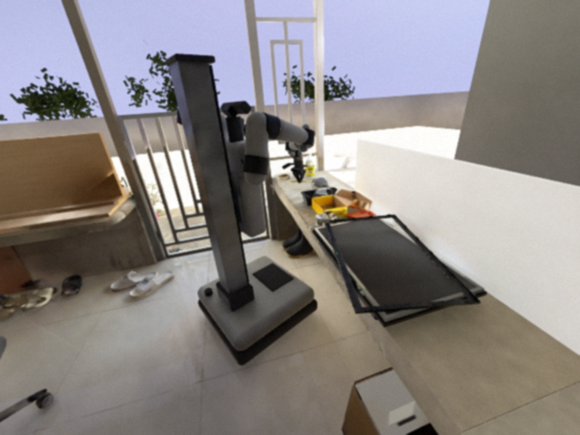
Give me the depth of the wooden furniture at (37,187). Measure in mm.
1380 mm

Give me the depth of the metal gate at (159,122). Measure in mm.
1553 mm

Give me the depth of the office chair at (43,399). Measure in mm.
973 mm

Give me the depth of the open cardboard box at (343,197). Measure in mm.
1310 mm

Give me the depth of pixel (559,71). Measure in mm.
542 mm

